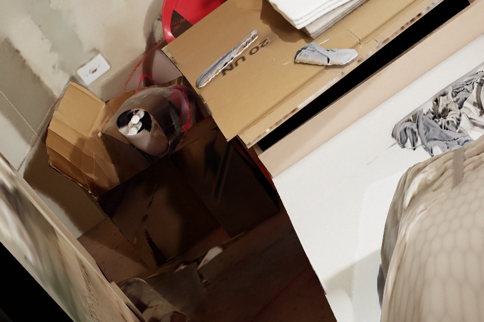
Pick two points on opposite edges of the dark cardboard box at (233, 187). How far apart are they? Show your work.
Real size ≈ 42.8 cm
Opposite edges: (189, 128), (259, 222)
Size in the image = √((259 - 189)² + (222 - 128)²) = 117 px
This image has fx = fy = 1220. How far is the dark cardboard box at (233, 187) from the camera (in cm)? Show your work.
Depth = focal length · real size / size in the image = 1220 · 42.8 / 117 = 446.3 cm
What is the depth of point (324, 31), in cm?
312.4
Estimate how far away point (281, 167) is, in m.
3.08
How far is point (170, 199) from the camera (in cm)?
434.9
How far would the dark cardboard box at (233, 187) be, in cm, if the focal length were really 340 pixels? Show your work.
Depth = focal length · real size / size in the image = 340 · 42.8 / 117 = 124.4 cm
